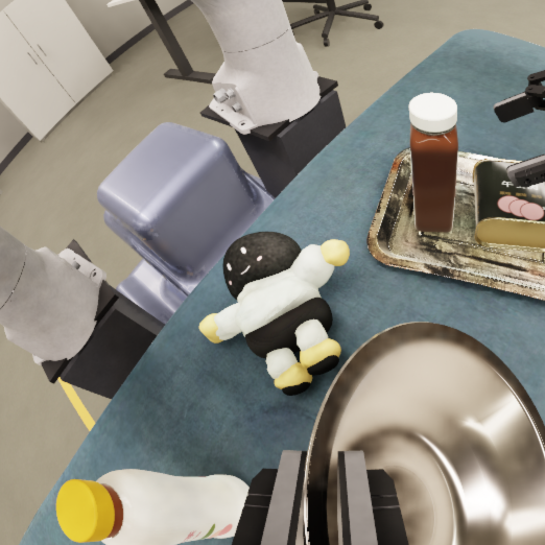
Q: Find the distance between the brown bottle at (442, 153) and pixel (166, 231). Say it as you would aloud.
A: four hundred thirty-one millimetres
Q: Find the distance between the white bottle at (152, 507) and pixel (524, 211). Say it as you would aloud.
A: four hundred sixteen millimetres
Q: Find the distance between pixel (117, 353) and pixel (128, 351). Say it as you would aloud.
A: twenty-two millimetres
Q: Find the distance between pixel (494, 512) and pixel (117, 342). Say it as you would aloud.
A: five hundred fifty-four millimetres
